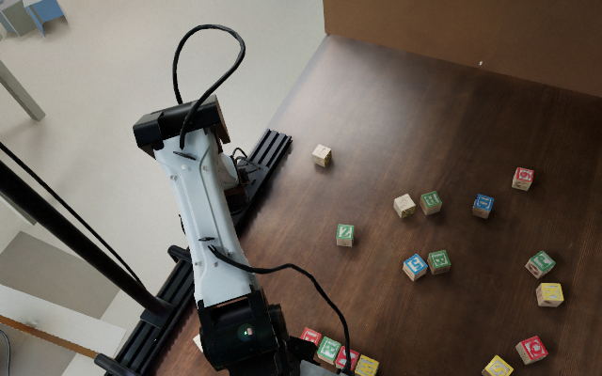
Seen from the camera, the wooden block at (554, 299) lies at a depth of 75.8 centimetres.
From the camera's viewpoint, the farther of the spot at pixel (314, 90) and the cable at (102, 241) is the spot at pixel (314, 90).
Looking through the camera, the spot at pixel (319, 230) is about 90.8 centimetres away.
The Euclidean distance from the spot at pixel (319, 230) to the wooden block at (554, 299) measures 41.5 centimetres.
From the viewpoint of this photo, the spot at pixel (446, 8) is 102.1 centimetres away.
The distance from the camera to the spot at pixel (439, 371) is 74.6 centimetres.
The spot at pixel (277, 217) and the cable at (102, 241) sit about 35.8 centimetres from each other.
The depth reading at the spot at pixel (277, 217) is 93.4 centimetres.
